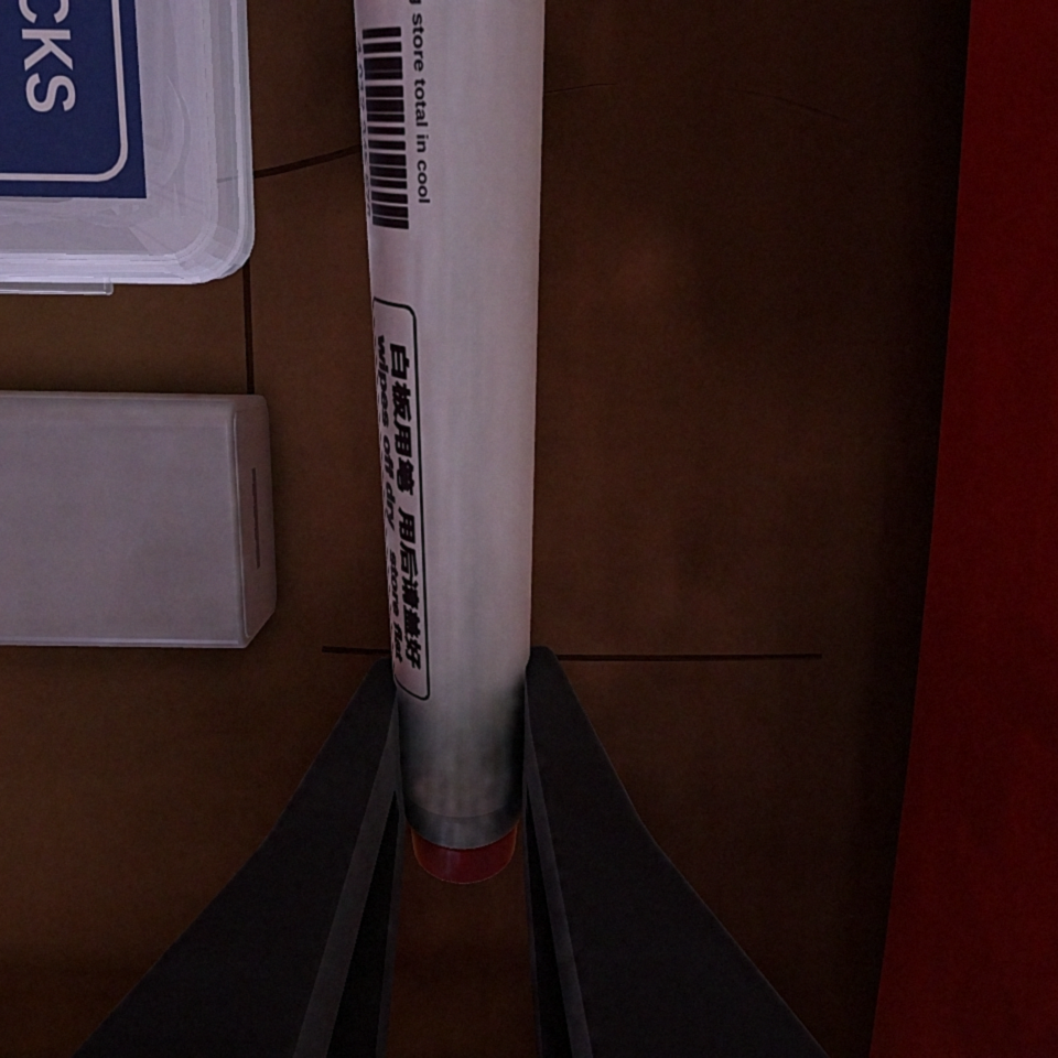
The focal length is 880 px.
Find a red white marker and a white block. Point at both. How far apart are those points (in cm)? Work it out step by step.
Red white marker: at (462, 446), depth ≈ 8.0 cm
White block: at (22, 536), depth ≈ 11.4 cm
Offset in the image plane ≈ 5.9 cm
Depth offset = 11.4 - 8.0 = 3.4 cm
Straight-line distance = √(offset in the image plane² + depth offset²) = √(5.9² + 3.4²) = 6.8 cm
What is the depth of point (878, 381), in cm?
13.3
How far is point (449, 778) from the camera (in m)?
0.097
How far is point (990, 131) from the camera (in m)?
0.107
